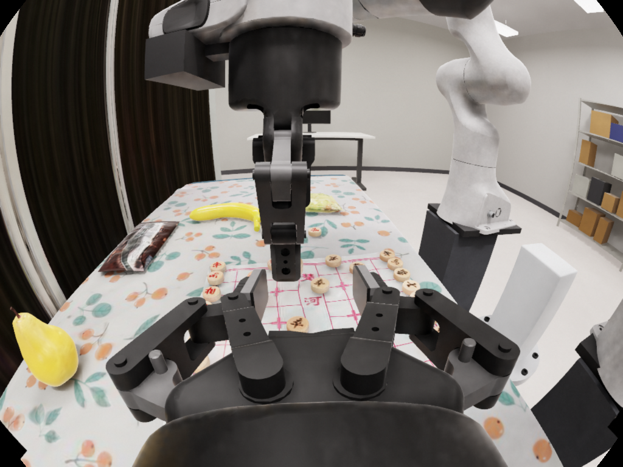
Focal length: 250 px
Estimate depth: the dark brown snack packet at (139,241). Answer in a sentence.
Seen from the camera, the dark brown snack packet at (139,241) lies at a depth of 16.2 inches.
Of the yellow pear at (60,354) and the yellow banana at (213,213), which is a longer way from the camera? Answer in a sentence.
Of the yellow pear at (60,354) and the yellow banana at (213,213), the one sitting further away is the yellow banana.
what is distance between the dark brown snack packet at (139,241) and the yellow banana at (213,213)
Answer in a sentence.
Taking depth into account, the dark brown snack packet at (139,241) and the yellow banana at (213,213) are 7.1 inches apart.
